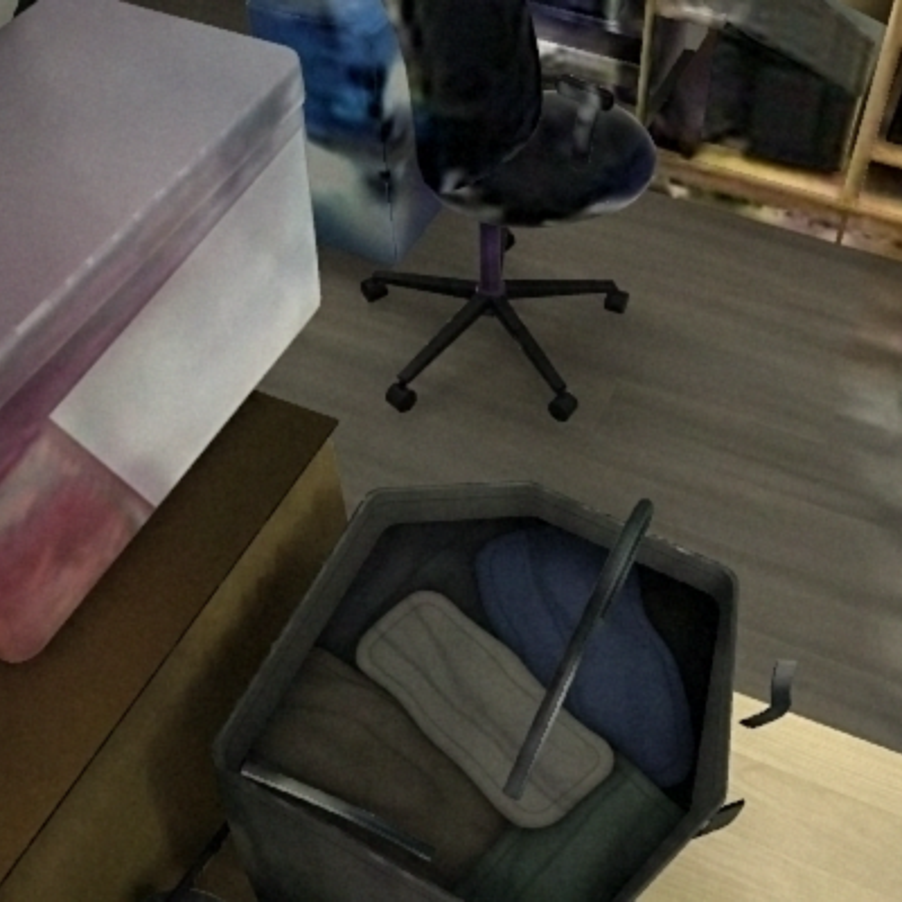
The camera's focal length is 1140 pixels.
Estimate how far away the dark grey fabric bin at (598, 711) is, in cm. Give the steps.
True span ≈ 39.4 cm
Edge pixels: (243, 691), (732, 691)
Span in the image = 732 - 243 = 489 px
Depth = focal length · true span / span in the image = 1140 · 39.4 / 489 = 91.9 cm
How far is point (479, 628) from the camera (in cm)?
98.2
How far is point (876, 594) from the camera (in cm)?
236.4
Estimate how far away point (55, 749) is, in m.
0.825
